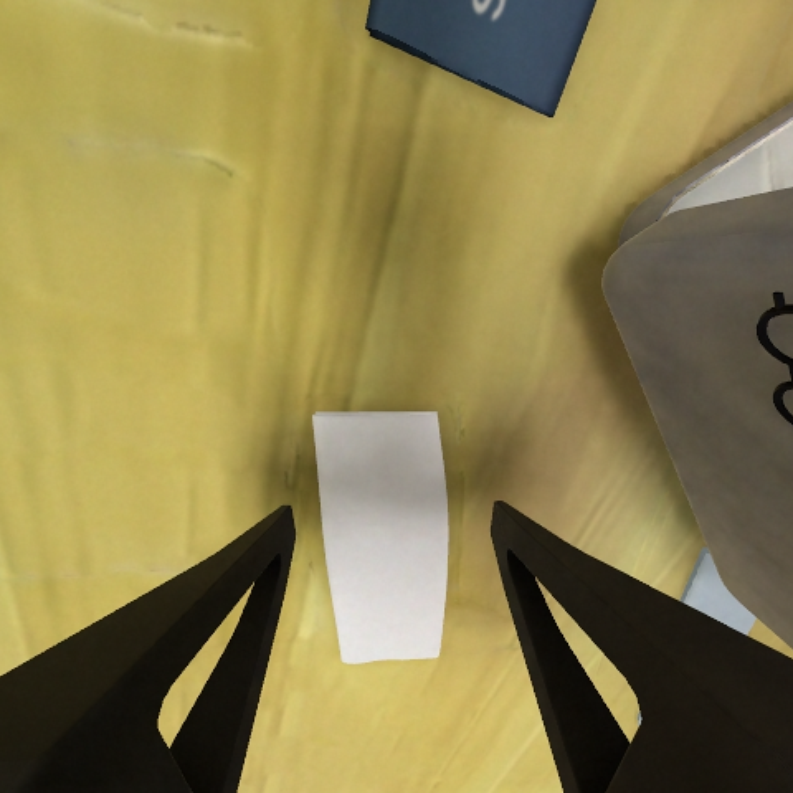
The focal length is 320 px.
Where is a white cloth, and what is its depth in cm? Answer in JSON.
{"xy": [379, 544], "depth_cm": 14.6}
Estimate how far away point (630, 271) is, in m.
0.07
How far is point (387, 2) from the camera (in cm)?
7.9
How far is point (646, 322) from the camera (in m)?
0.08
